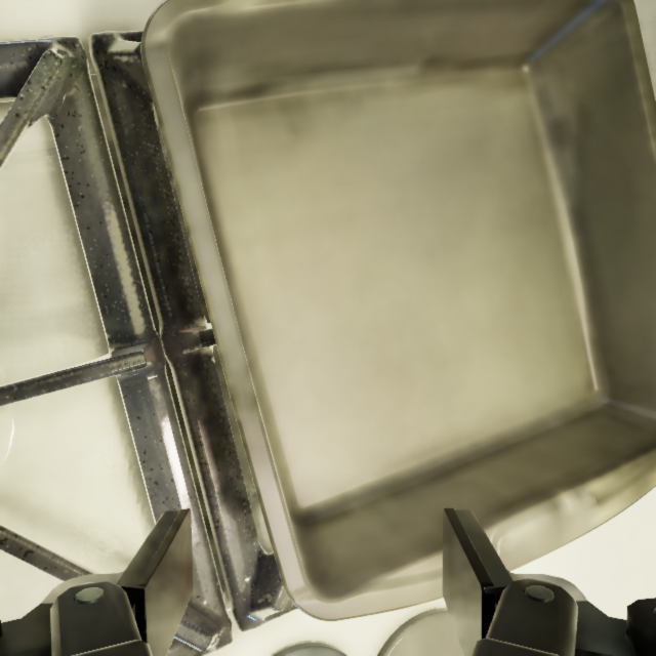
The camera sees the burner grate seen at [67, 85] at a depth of 250 millimetres.
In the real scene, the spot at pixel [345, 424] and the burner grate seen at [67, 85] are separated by 179 millimetres, point to point.
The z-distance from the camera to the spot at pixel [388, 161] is 283 millimetres.
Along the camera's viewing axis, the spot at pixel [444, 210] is 294 millimetres out.
